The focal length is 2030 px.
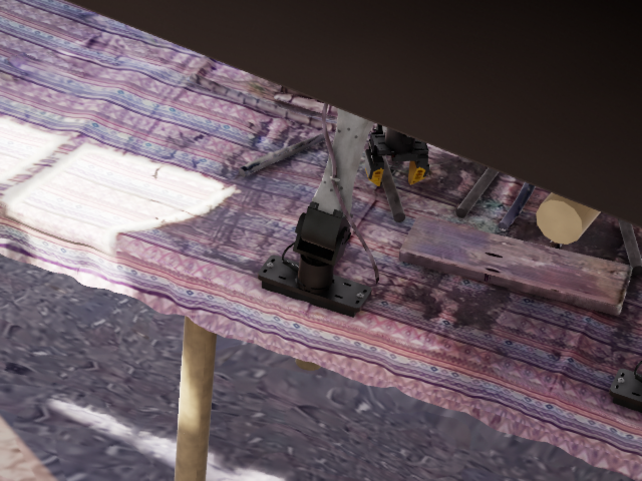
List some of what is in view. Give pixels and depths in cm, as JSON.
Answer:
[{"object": "wooden block", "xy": [595, 290], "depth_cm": 367.8}, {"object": "jointed stalk", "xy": [289, 99], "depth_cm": 411.7}]

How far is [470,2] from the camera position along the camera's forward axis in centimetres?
223.6

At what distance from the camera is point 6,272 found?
4.897m

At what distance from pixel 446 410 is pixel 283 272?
1.120 m

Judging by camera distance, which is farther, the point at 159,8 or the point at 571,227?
the point at 159,8

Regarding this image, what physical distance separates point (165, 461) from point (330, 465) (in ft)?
1.188

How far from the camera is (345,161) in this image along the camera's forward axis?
352.8 centimetres

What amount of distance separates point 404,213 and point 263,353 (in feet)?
3.330

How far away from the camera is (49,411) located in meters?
4.478

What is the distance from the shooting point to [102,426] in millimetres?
4455

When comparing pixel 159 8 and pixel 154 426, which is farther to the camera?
pixel 154 426

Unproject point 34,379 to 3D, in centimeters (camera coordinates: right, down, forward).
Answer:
(-64.5, 31.3, 456.5)

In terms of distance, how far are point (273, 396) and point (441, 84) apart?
8.476 ft

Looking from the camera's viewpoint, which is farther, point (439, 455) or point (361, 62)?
point (439, 455)

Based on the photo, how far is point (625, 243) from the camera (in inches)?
150.23

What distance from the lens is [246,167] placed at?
3.912 metres

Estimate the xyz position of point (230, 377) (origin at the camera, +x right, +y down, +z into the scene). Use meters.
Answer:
(-0.208, 0.314, 4.657)

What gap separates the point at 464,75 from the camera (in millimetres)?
2114
